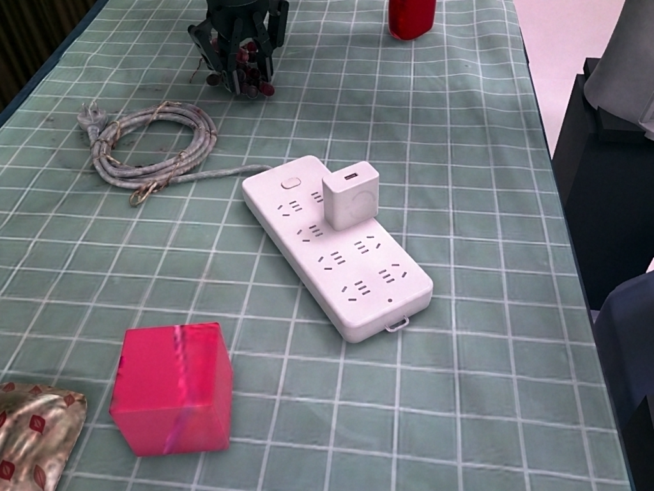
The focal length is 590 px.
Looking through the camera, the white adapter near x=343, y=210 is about 55 centimeters away.
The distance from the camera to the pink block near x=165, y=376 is 42 centimeters.
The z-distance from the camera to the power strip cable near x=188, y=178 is 68 centimeters.
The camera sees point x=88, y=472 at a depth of 44 centimeters.
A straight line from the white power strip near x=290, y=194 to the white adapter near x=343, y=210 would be 8 centimeters long.
